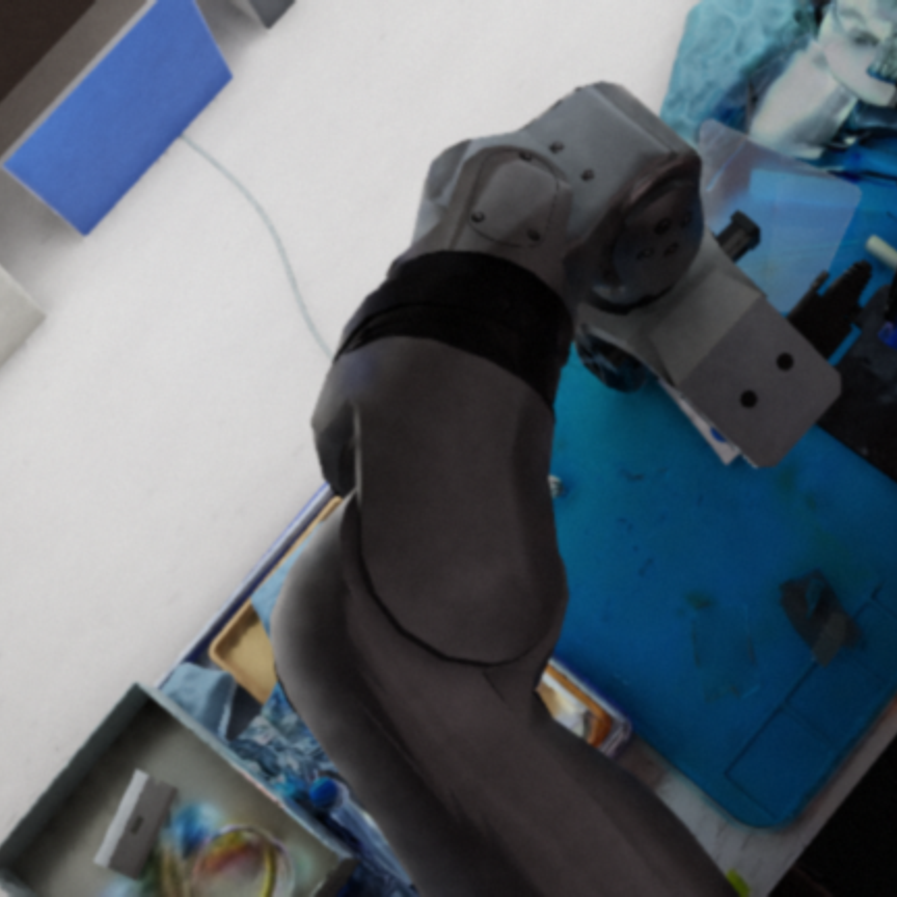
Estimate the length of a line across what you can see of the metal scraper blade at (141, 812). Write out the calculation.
Actual size ~ 3.5 cm
Edges: (117, 865), (155, 783)
Size in the image = sqrt((155 - 117)**2 + (865 - 783)**2) = 90 px
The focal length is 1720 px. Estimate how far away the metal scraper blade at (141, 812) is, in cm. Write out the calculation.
Depth = focal length * actual size / size in the image = 1720 * 3.5 / 90 = 66.9 cm
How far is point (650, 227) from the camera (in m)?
0.553
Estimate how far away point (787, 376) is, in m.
0.620
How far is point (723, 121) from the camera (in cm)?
75.8
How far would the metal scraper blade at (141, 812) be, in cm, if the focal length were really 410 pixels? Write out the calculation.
Depth = focal length * actual size / size in the image = 410 * 3.5 / 90 = 15.9 cm
